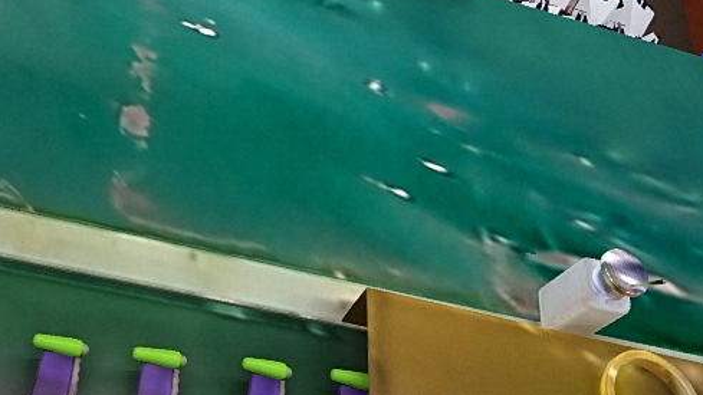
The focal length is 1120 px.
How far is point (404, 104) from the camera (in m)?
1.145
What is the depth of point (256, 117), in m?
1.070
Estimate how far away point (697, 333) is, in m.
1.122
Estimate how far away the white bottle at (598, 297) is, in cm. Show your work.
Actual size ≈ 6.1 cm
Endpoints: (575, 263), (615, 320)
Apparent size = √((615 − 575)² + (320 − 263)²) = 70 px
Distance = focal length × actual size ÷ apparent size = 1120 × 6.1 ÷ 70 = 97.6 cm
